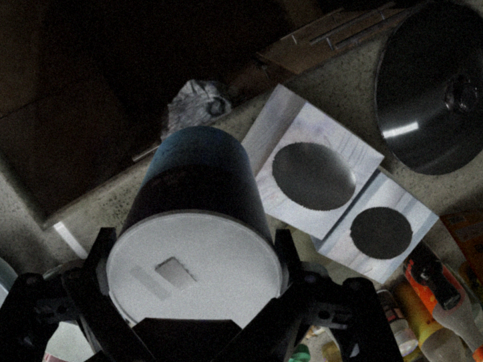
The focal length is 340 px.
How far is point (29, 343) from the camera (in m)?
0.106
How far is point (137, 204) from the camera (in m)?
0.169
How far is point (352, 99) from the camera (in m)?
0.419
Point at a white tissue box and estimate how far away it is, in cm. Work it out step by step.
Pixel: (299, 184)
Endpoints: (268, 214), (332, 118)
Span in the image = sqrt((332 - 268)^2 + (214 - 118)^2) = 115 px
True span ≈ 11.2 cm
Depth = focal length * true span / span in the image = 340 * 11.2 / 115 = 33.1 cm
